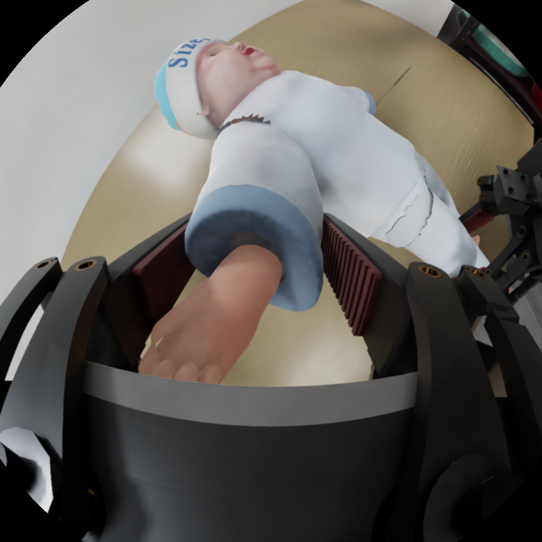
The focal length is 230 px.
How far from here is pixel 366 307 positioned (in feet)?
0.188

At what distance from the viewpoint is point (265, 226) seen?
6.8 centimetres

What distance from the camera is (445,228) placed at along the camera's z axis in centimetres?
15.3

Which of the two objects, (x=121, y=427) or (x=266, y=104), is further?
(x=266, y=104)

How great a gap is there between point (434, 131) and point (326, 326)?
1.405ft

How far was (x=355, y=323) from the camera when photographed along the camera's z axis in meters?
0.062

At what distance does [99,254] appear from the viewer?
0.381 meters

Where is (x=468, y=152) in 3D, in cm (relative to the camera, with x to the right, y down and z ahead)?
(40.4, -24.2, 28.8)

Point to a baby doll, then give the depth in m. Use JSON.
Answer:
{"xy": [295, 162], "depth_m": 0.101}

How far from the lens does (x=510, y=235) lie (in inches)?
4.03

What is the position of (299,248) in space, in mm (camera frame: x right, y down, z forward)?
(9, -7, 67)

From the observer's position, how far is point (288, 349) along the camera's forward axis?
0.335 metres

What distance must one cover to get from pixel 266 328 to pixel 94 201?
46.6 centimetres

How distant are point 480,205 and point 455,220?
0.123ft

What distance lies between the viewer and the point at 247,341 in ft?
0.243

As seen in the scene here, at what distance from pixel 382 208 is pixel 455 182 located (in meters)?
0.317

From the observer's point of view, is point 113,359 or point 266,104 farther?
point 266,104

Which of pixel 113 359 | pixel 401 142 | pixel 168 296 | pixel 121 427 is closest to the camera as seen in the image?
pixel 121 427
